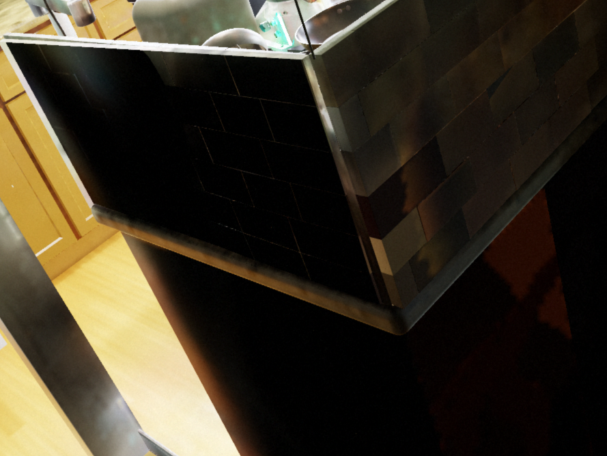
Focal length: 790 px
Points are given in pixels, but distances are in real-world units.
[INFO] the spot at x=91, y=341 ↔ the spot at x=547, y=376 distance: 1.84 meters
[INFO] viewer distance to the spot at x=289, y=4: 1.70 meters
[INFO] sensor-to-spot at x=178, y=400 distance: 2.24 meters
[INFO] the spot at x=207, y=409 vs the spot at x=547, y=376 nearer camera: the spot at x=547, y=376
